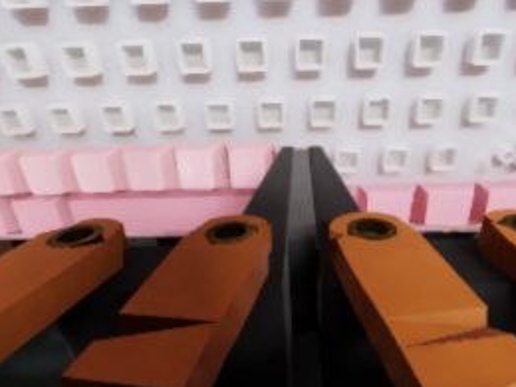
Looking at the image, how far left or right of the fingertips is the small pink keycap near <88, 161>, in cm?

Left by 7.8 centimetres.

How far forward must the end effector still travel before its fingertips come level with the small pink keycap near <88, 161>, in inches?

0.3 inches.

